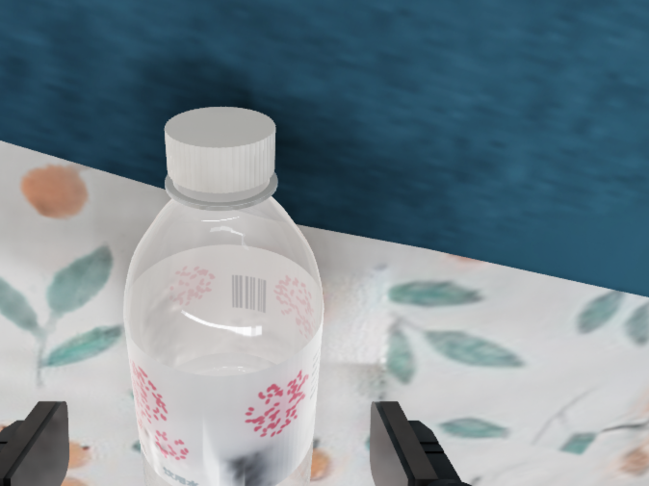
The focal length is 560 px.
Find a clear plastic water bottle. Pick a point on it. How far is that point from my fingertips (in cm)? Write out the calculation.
Where the fingertips would meet: at (220, 421), depth: about 16.4 cm
Clear plastic water bottle: at (241, 368), depth: about 15.4 cm
Ahead = object depth - fingertip depth = 15.4 - 16.4 = -1.0 cm
Right of the fingertips: about 0.6 cm
Down from the fingertips: about -1.9 cm
Total distance = sqrt(ahead^2 + right^2 + down^2) = sqrt((-1.0)^2 + 0.6^2 + (-1.9)^2) = 2.2 cm
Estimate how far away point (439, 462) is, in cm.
13.3
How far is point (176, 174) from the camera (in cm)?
15.1
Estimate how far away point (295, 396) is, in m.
0.17
